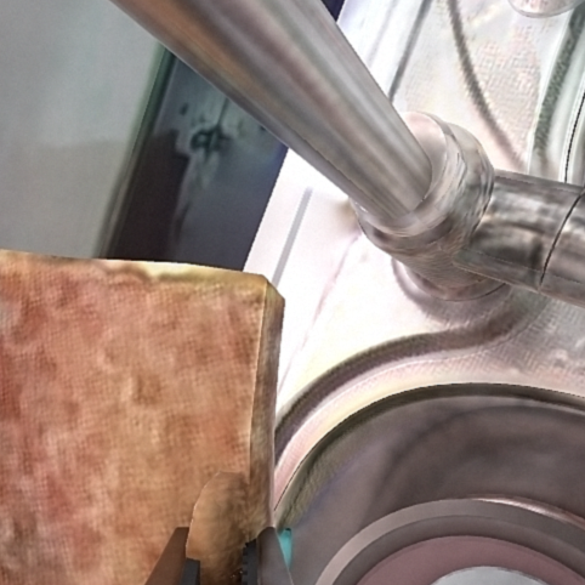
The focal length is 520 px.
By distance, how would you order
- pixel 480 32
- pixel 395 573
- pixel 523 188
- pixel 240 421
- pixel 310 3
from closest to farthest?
pixel 310 3 < pixel 240 421 < pixel 523 188 < pixel 480 32 < pixel 395 573

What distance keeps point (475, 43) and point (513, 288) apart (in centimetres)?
11.2

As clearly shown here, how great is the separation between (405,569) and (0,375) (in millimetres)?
268

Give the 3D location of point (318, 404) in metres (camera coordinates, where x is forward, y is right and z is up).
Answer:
(0.271, 0.013, -0.060)

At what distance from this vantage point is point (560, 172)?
0.236 meters

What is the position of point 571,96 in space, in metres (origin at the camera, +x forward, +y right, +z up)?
(0.238, 0.115, 0.080)

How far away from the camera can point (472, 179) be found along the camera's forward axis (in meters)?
0.167

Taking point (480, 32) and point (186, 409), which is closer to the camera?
point (186, 409)

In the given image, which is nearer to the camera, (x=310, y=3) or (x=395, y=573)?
(x=310, y=3)

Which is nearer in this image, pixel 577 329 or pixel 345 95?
pixel 345 95

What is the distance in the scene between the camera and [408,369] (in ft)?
0.826

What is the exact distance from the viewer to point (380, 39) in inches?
10.88

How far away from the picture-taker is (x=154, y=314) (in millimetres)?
133

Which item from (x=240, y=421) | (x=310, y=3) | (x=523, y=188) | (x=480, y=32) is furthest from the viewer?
(x=480, y=32)

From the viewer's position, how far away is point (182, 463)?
0.392ft

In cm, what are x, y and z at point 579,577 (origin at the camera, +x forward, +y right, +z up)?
(27.3, 15.1, -15.1)

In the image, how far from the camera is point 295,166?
28.6 centimetres

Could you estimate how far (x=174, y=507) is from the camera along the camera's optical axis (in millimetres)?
118

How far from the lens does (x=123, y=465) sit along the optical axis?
12.3 cm

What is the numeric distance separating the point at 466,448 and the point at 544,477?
0.051 meters

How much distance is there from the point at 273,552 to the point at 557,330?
0.170 meters

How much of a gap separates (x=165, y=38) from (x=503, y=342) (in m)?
0.198

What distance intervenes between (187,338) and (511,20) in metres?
0.209
